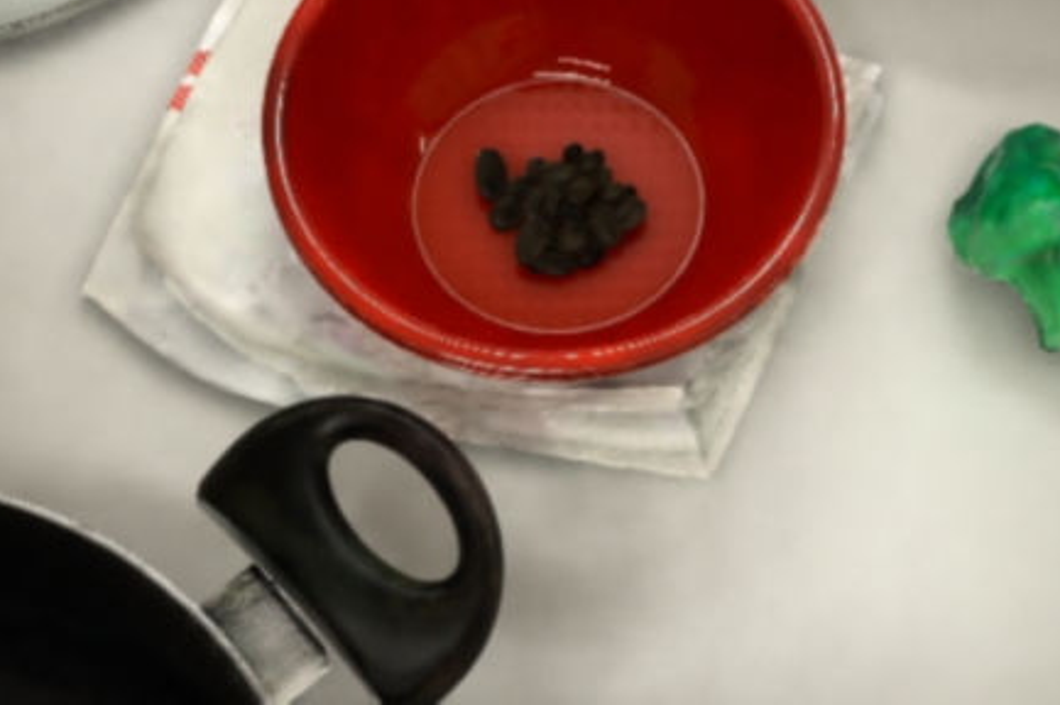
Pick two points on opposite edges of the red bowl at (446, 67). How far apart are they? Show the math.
Physical size ~ 16.0 cm
Edges: (262, 148), (844, 148)
Apparent size = 844 - 262 = 582 px
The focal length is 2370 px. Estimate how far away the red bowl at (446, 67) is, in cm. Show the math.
Distance from the camera = focal length * physical size / apparent size = 2370 * 16.0 / 582 = 65.2 cm
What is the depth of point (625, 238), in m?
0.698
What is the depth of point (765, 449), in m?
0.679
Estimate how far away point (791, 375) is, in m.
0.689
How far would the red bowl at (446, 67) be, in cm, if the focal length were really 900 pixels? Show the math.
Distance from the camera = focal length * physical size / apparent size = 900 * 16.0 / 582 = 24.7 cm
